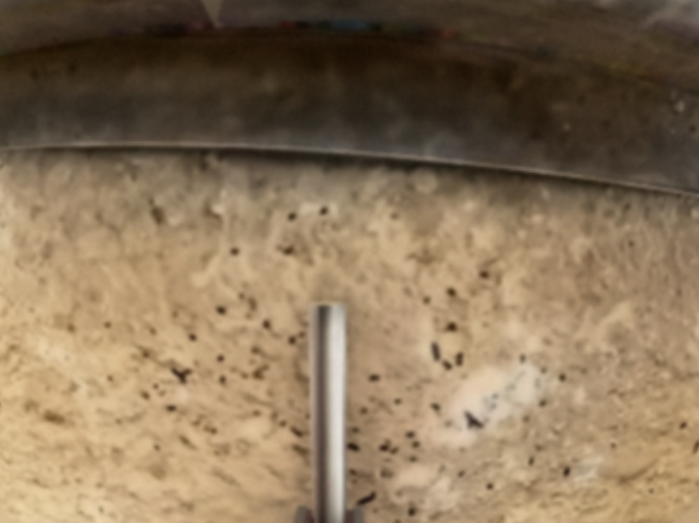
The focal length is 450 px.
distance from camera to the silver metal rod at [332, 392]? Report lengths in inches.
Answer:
5.7 in.
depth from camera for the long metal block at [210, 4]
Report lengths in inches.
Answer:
5.1 in.
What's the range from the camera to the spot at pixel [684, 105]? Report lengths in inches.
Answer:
5.8 in.
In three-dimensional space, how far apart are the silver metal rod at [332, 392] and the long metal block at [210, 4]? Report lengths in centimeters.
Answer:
13.8 cm.
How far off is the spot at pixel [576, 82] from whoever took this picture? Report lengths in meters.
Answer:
0.148 m.
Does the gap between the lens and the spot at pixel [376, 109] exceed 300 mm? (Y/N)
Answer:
N.
